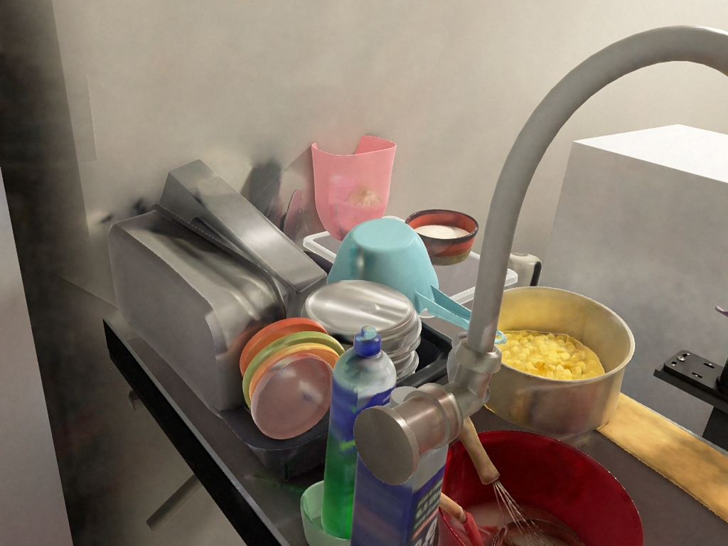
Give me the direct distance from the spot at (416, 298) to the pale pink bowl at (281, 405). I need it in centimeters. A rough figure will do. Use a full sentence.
The vector from the spot at (416, 298) to the pale pink bowl at (281, 405) has a length of 29 cm.
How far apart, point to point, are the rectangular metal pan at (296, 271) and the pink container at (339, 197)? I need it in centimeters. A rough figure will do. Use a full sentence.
The estimated distance from the pink container at (339, 197) to the rectangular metal pan at (296, 271) is 26 cm.
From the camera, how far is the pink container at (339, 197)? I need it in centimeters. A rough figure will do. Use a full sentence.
Along the camera's viewing axis, the pink container at (339, 197) is 95 cm out.
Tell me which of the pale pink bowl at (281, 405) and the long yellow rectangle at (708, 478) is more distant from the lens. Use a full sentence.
Seen from the camera, of the pale pink bowl at (281, 405) and the long yellow rectangle at (708, 478) the further one is the long yellow rectangle.
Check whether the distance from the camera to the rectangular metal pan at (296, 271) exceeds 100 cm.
No
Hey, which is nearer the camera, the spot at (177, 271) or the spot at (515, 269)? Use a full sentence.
Weighing the spot at (177, 271) against the spot at (515, 269) for camera distance, the nearer is the spot at (177, 271).
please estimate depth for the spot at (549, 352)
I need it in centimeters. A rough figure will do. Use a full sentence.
The spot at (549, 352) lies at roughly 86 cm from the camera.
